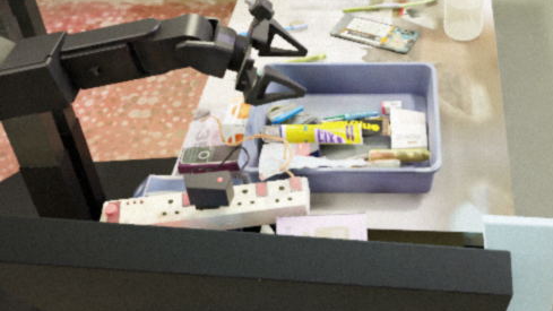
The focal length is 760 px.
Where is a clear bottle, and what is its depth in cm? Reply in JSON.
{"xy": [465, 25], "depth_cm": 139.7}
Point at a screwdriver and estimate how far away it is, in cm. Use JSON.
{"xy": [418, 153], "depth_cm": 116.1}
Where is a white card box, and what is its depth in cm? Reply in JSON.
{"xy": [404, 129], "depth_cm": 121.2}
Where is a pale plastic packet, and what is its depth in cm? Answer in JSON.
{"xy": [273, 164], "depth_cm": 108.8}
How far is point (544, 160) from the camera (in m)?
2.30
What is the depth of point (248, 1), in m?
1.11
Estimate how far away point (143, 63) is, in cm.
114.1
